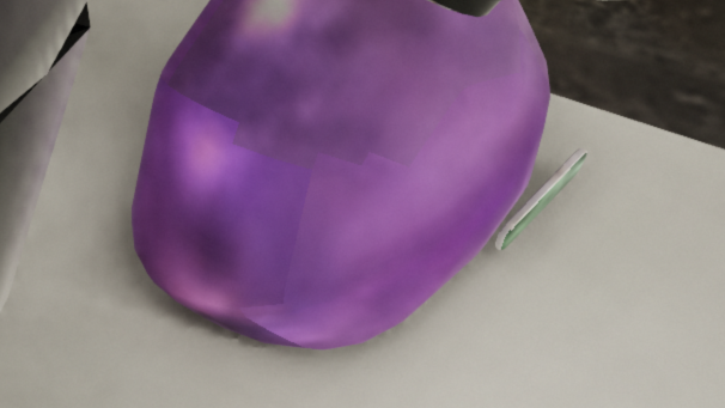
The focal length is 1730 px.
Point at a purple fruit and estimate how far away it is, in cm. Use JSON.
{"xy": [390, 164], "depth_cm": 27.1}
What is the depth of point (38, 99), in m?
0.140
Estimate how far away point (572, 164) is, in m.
0.316
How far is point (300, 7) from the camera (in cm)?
26.9
